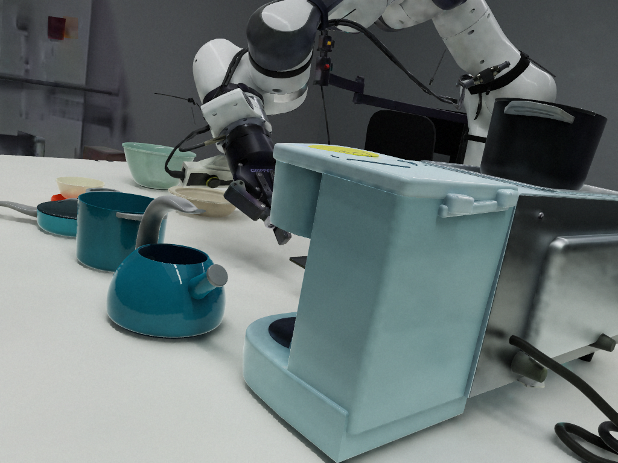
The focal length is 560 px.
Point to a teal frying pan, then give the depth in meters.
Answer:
(54, 222), 0.797 meters

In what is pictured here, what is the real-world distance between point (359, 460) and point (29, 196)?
843mm

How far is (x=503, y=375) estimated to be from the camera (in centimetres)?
49.1

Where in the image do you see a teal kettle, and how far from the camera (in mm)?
(162, 278), 531 mm

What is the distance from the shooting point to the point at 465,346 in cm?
44.5

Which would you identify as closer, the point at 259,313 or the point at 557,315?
the point at 557,315

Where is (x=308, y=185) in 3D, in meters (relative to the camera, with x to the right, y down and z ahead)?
(-0.001, -0.034, 0.421)

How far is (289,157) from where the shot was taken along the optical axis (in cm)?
42.8

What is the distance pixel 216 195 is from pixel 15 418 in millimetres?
832

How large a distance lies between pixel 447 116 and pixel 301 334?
1.34m

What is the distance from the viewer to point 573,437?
0.49 metres

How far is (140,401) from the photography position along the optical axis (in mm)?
428

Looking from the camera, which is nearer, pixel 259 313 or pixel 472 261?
pixel 472 261

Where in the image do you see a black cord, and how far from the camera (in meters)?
(559, 369), 0.454 meters

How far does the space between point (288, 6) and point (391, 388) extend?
1.967 feet

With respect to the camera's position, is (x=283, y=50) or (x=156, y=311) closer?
(x=156, y=311)

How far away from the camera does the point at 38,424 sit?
38.1cm

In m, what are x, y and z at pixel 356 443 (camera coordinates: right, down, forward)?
(0.034, 0.149, 0.393)

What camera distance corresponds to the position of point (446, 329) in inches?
16.51

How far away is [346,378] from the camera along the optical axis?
38.0 centimetres
